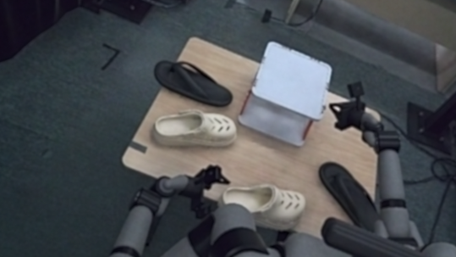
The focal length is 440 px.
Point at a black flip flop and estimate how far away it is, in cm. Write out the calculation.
Pixel: (192, 87)
Edge pixels: (154, 66), (232, 99)
Size in the image = sqrt((232 - 154)**2 + (99 - 66)**2) = 85 px
Physical size ~ 28.7 cm
Distance from the camera = focal length * physical size / size in the image = 440 * 28.7 / 85 = 148.6 cm
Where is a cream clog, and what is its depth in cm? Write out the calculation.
Pixel: (214, 133)
Edge pixels: (152, 127), (236, 129)
Size in the image = sqrt((236 - 152)**2 + (129 - 127)**2) = 84 px
Physical size ~ 25.6 cm
Distance from the camera = focal length * physical size / size in the image = 440 * 25.6 / 84 = 134.1 cm
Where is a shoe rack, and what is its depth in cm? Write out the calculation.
Pixel: (279, 82)
Edge pixels: (271, 138), (304, 55)
Size in the image = sqrt((304 - 271)**2 + (138 - 55)**2) = 89 px
Physical size ~ 31.0 cm
Distance from the camera = focal length * physical size / size in the image = 440 * 31.0 / 89 = 153.3 cm
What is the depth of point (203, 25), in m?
2.644
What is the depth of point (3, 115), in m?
1.910
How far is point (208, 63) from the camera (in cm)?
162.2
